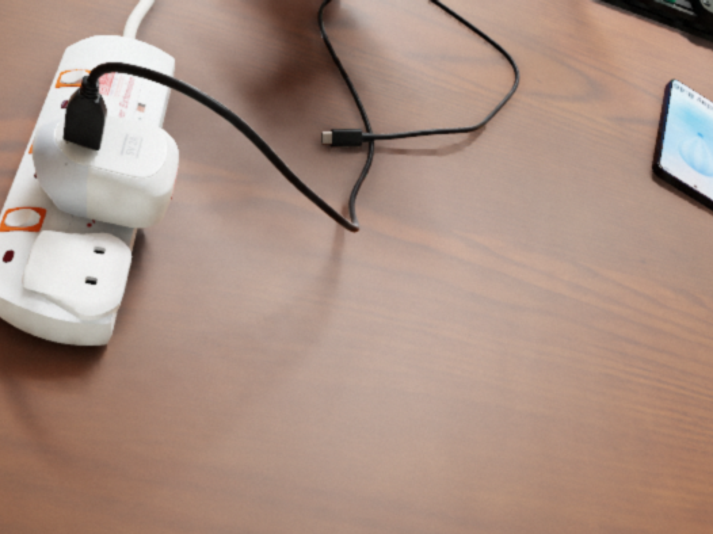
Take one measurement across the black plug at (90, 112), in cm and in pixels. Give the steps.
Actual size ≈ 1.7 cm
Opposite edges: (66, 108), (106, 115)
Apparent size = √((106 − 66)² + (115 − 108)²) = 41 px
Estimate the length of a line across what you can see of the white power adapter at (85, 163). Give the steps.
Actual size ≈ 6.6 cm
Opposite edges: (32, 153), (174, 182)
Apparent size = √((174 − 32)² + (182 − 153)²) = 145 px
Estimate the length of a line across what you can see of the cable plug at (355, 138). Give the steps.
Actual size ≈ 3.9 cm
Opposite edges: (321, 138), (375, 138)
Apparent size = 375 − 321 = 54 px
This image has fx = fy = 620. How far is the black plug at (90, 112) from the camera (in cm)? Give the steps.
Depth = focal length × actual size ÷ apparent size = 620 × 1.7 ÷ 41 = 25.7 cm
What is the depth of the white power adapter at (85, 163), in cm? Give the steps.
Depth = focal length × actual size ÷ apparent size = 620 × 6.6 ÷ 145 = 28.2 cm
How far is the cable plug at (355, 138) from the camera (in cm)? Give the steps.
Depth = focal length × actual size ÷ apparent size = 620 × 3.9 ÷ 54 = 44.8 cm
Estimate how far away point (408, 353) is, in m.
0.36
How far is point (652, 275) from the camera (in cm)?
46.0
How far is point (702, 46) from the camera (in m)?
0.69
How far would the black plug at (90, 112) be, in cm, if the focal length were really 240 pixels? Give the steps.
Depth = focal length × actual size ÷ apparent size = 240 × 1.7 ÷ 41 = 10.0 cm
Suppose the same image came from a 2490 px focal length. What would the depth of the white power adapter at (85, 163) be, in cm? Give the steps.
Depth = focal length × actual size ÷ apparent size = 2490 × 6.6 ÷ 145 = 113.3 cm
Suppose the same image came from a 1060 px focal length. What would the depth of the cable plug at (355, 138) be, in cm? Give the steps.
Depth = focal length × actual size ÷ apparent size = 1060 × 3.9 ÷ 54 = 76.6 cm
